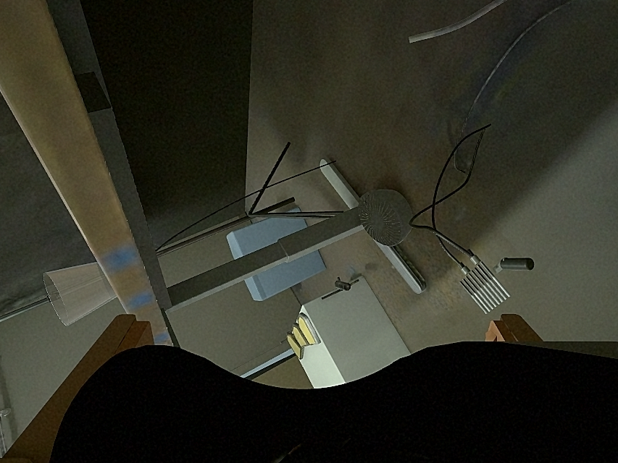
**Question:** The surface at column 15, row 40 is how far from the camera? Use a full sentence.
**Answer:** The camera is 13.2 cm from the surface at column 15, row 40.

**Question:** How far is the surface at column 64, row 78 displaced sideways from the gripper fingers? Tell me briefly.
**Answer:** Best guess: 9.3 cm to the left.

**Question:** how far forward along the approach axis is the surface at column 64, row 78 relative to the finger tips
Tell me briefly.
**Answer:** That'd be 9.1 cm.

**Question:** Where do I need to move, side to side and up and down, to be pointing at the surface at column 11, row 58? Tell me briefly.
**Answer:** That's 10.2 cm to the left and 5.4 cm up.

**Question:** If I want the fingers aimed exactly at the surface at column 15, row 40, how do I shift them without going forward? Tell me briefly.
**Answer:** Shift 9.8 cm to the left and 6.0 cm up.

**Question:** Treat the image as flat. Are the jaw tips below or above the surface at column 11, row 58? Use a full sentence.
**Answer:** In the image, the jaw tips are below the surface at column 11, row 58.

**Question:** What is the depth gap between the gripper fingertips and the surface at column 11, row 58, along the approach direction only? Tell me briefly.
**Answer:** 7.9 cm along the approach axis.

